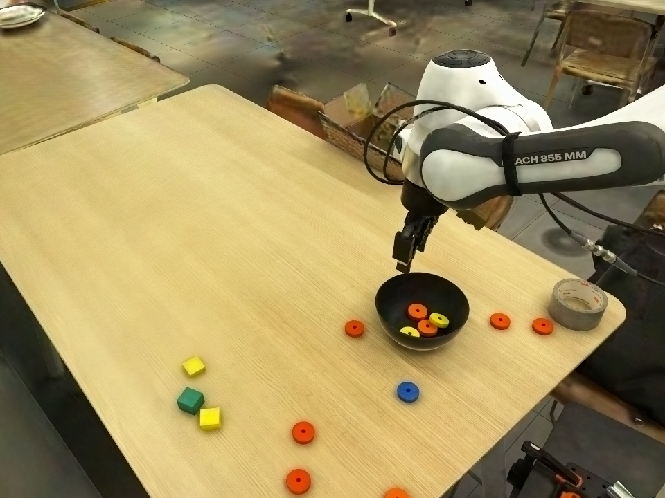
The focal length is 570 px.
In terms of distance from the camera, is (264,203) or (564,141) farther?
(264,203)

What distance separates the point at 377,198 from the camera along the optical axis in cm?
143.6

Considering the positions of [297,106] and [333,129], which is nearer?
[333,129]

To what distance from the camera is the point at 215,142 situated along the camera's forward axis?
5.465 ft

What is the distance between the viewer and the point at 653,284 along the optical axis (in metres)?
1.327

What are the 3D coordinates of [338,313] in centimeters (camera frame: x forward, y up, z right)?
(113.3, -12.9, 1.1)

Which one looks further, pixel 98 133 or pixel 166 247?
pixel 98 133

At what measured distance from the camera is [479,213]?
77.0cm

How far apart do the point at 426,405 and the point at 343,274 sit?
354 millimetres

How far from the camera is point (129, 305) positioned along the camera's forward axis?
3.768 feet

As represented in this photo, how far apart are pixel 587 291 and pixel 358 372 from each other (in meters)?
0.481

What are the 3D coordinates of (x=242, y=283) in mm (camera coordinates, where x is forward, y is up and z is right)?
(1200, -73, -193)

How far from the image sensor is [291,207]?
4.622 feet

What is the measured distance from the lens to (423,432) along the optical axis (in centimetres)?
93.2

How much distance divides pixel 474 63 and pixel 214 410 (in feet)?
2.172

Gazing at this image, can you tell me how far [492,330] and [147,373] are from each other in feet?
2.131

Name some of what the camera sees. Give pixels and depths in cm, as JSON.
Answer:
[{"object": "grey tape roll", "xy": [577, 292], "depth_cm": 115.1}]

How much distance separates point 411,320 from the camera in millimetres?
1115
